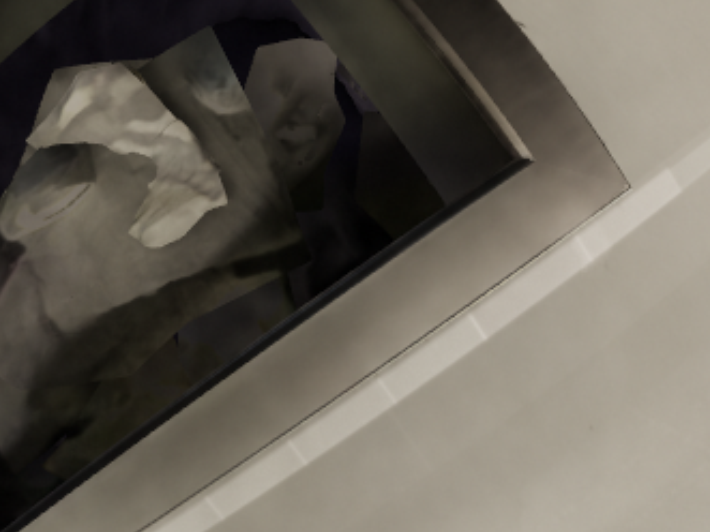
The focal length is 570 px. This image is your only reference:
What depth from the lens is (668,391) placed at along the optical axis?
4.41 inches

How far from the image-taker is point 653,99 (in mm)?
114

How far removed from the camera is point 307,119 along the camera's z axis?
1.134 ft

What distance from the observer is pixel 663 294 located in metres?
0.113

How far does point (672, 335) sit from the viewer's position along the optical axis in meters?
0.112

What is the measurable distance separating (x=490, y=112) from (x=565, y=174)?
0.020 meters

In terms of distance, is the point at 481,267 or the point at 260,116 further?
the point at 260,116

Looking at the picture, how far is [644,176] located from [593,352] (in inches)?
1.57

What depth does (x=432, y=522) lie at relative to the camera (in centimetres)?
11.0

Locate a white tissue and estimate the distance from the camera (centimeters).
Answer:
(114, 123), 28.6 centimeters

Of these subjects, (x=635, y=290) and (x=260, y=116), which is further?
(x=260, y=116)

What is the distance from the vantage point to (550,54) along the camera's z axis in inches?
4.47

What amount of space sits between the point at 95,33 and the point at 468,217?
0.332 metres

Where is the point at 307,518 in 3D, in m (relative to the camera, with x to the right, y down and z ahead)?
(-0.010, 0.052, 0.110)

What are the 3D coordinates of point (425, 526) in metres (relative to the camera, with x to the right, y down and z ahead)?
(0.015, 0.054, 0.110)

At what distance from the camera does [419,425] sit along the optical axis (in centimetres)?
11.1

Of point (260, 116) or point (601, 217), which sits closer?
point (601, 217)

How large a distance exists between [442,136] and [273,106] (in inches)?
8.58
